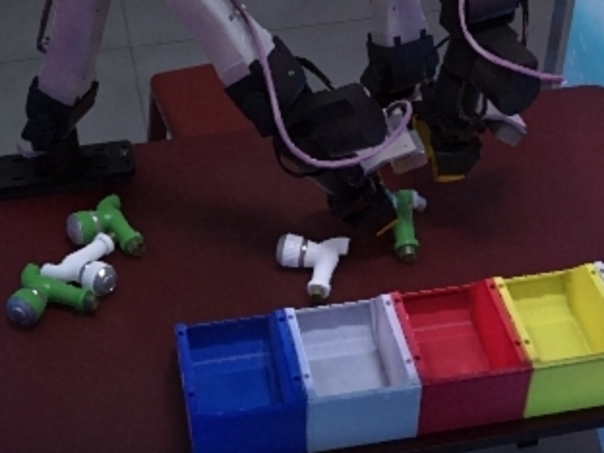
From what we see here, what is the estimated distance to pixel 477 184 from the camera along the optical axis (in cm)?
154.7

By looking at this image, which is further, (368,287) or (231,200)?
(231,200)

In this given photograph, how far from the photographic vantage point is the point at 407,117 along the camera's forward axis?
1260 mm

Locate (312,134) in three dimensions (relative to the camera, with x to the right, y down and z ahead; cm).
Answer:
(1.2, -10.3, 129.4)

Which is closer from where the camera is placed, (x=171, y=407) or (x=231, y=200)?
(x=171, y=407)

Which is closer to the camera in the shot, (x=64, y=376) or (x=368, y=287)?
(x=64, y=376)

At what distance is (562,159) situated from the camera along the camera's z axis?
1586 mm

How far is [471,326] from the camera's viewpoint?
134.7cm

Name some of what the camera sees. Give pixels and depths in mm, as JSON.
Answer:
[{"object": "multicolour storage box", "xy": [403, 390], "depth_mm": 1172}, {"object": "green faucet", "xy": [51, 289], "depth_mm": 1363}, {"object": "white faucet", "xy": [86, 260], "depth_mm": 1392}]

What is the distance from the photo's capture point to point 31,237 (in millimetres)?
1472

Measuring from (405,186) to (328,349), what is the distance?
1.037ft

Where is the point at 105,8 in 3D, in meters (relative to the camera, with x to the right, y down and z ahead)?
(-0.228, -0.252, 1.341)

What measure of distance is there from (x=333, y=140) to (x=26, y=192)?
47.0cm

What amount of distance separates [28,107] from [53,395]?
38.7cm

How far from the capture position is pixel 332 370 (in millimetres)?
1296

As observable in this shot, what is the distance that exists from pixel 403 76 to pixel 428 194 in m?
0.159

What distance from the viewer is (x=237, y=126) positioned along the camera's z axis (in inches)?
83.21

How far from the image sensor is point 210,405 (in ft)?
4.127
